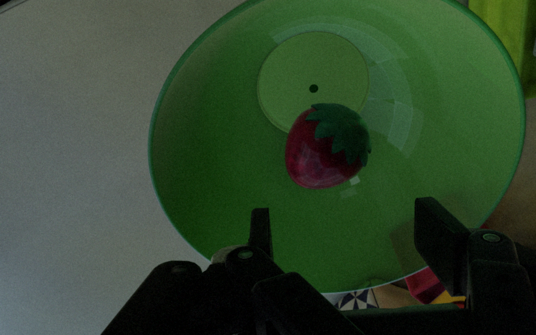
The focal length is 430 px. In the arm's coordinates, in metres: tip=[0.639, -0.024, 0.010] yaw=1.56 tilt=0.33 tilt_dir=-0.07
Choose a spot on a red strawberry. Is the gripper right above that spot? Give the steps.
Red strawberry: at (311, 163)
Spot straight below the gripper: (326, 151)
Offset right in the image ≈ -0.008 m
Offset up in the image ≈ -0.007 m
Image right, in the arm's axes = (cos(yaw), sin(yaw)) = (cos(1.56), sin(1.56)) = (0.011, 1.000)
Image up, in the arm's axes = (-sin(yaw), cos(yaw)) = (-1.000, 0.011)
Move = offset right * image right + offset up * image up = -0.008 * (0.011, 1.000) + (-0.007) * (-1.000, 0.011) = (0.007, -0.008) m
New position = tip + move = (0.639, -0.024) + (0.007, -0.008) = (0.646, -0.032) m
Length of the move = sqrt(0.007^2 + (-0.008)^2) = 0.011 m
Lined up (within 0.02 m)? 0.011 < 0.02, so yes
